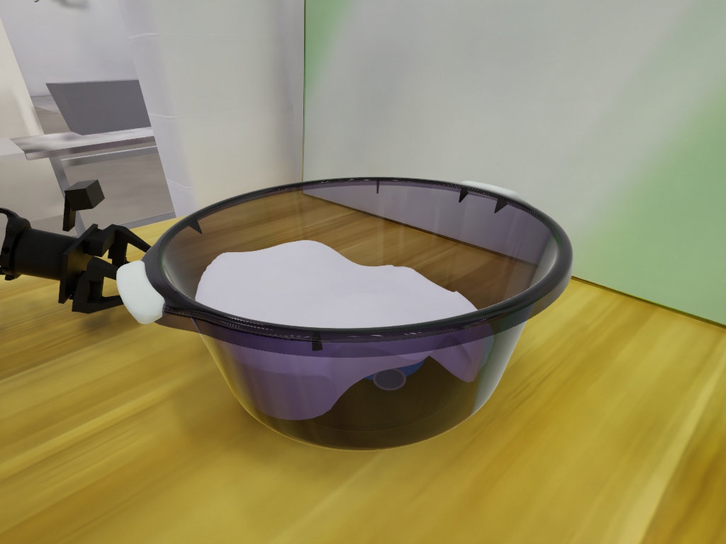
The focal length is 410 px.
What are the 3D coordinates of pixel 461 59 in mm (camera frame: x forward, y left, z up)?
(653, -156, 339)

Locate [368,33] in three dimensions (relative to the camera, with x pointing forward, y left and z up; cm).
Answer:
(77.3, -1.0, 44.9)

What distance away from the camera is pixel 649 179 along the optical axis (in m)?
0.507

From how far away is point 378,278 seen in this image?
48.0cm

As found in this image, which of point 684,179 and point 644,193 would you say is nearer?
point 684,179

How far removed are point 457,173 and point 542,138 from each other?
0.149 metres

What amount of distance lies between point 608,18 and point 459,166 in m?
0.271

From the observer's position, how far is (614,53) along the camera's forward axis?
0.508m

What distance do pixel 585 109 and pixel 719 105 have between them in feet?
0.453

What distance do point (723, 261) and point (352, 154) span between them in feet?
2.090

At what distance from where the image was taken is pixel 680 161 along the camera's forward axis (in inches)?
18.96

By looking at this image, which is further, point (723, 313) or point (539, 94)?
point (539, 94)

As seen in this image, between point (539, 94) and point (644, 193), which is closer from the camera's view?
point (644, 193)

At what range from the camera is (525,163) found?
61.5cm

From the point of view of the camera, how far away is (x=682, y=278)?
19.71 inches

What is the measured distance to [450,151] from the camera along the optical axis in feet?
2.302

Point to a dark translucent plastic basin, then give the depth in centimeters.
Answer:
[358, 375], 26.3 centimeters

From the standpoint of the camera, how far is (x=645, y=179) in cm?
51.0
